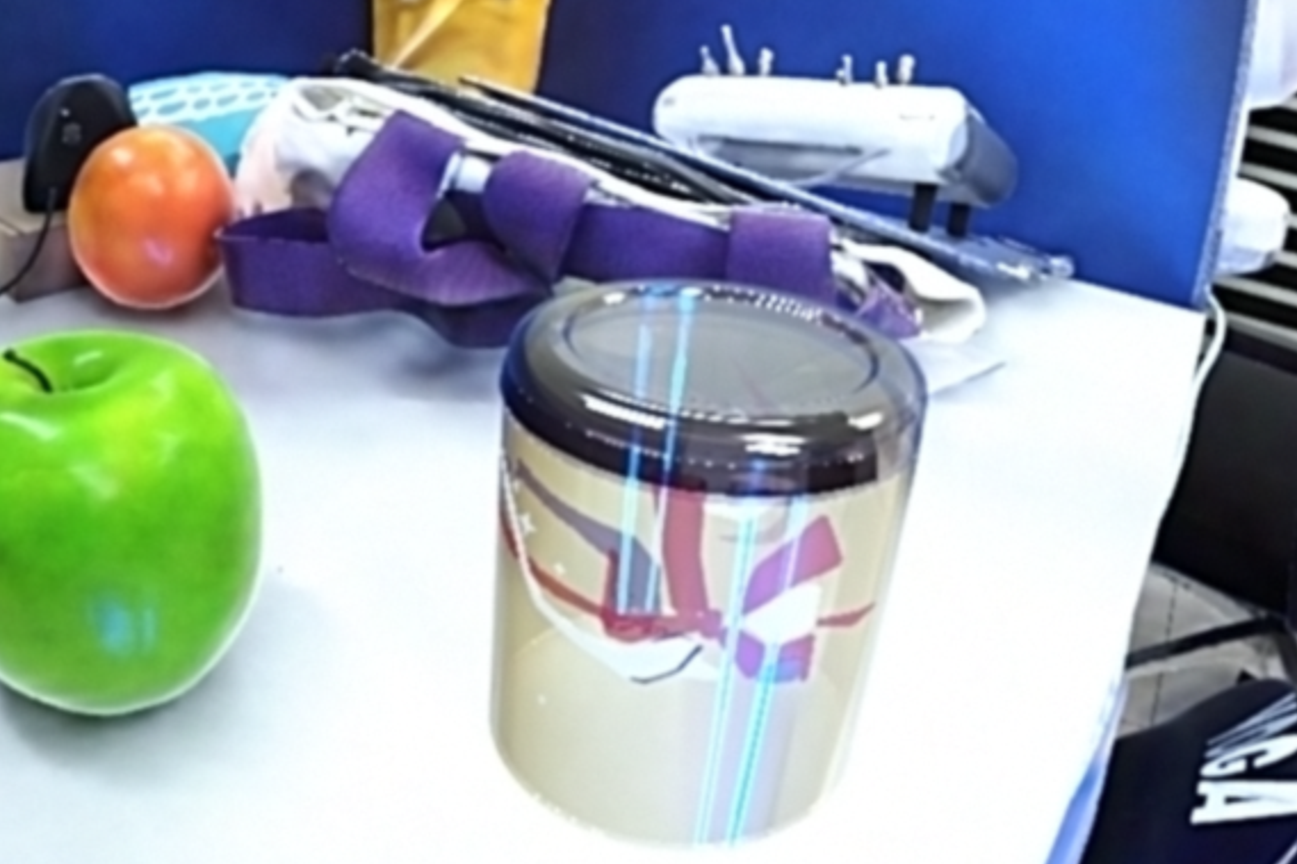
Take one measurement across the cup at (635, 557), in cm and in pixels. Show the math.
Real span: about 7.0 cm
Endpoints: (494, 537), (890, 594)
Span in the image = sqrt((890 - 494)^2 + (594 - 537)^2) = 400 px
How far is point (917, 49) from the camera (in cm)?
59.7
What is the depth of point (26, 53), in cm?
50.7
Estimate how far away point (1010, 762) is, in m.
0.195
